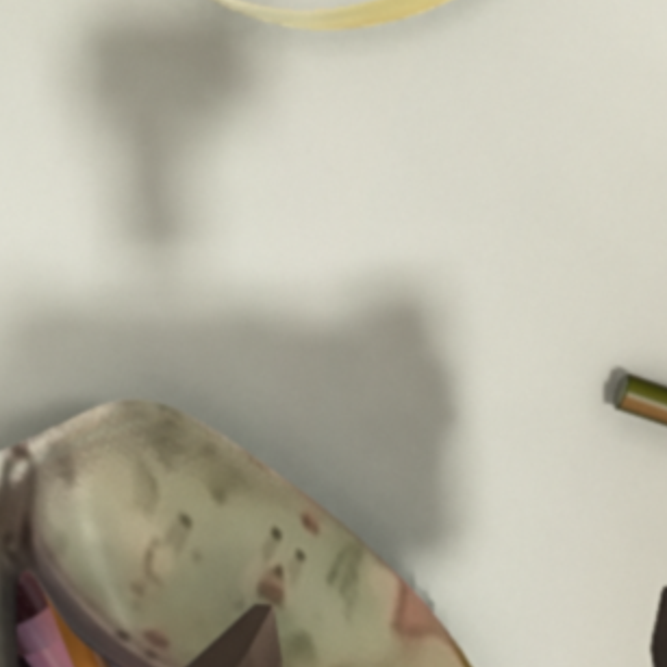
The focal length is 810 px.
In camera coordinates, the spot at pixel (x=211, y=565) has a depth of 18 cm.
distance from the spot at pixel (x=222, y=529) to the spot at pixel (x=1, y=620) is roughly 6 cm
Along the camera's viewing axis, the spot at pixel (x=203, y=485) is 18 cm out.
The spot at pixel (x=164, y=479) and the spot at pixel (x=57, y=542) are 3 cm apart.
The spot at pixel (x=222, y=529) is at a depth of 18 cm.
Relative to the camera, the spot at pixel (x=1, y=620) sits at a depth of 17 cm.
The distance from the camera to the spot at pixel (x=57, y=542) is 17 cm.
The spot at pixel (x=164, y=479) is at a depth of 18 cm.
